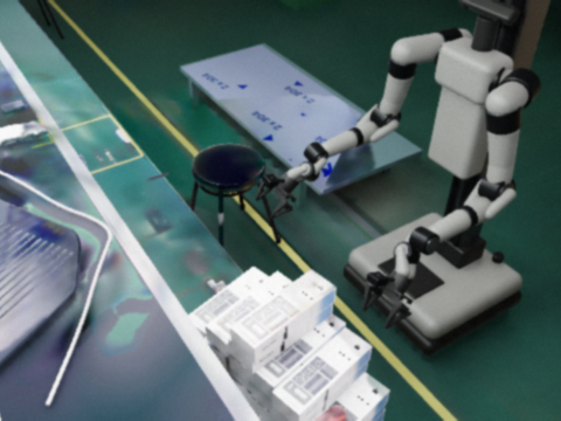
| depth order the black round stool at (247, 171) vs the spot at (251, 309) - farther | the black round stool at (247, 171) |
| distance from camera to the spot at (560, 316) | 240.5 cm |
| the spot at (168, 371) z distance from camera | 91.7 cm |
| closest between the spot at (96, 292) and the spot at (77, 115) | the spot at (96, 292) |
| depth reading for the spot at (244, 350) | 106.6 cm |
| the spot at (77, 115) ↔ the black round stool at (247, 171) distance | 66.6 cm |
| dist the spot at (251, 309) to the spot at (149, 317) | 26.6 cm |
